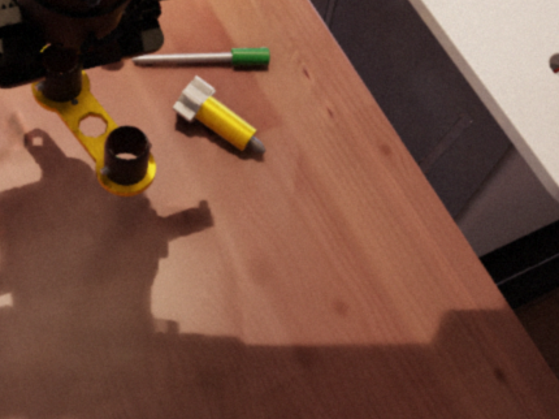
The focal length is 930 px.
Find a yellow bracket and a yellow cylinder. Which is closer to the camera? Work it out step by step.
Yellow bracket: pixel (52, 91), depth ≈ 59.1 cm
Yellow cylinder: pixel (230, 122), depth ≈ 68.5 cm
Comparison: 59.1 < 68.5
Answer: yellow bracket
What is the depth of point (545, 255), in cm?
139.6
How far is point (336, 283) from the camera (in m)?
0.658
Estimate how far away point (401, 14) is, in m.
1.079
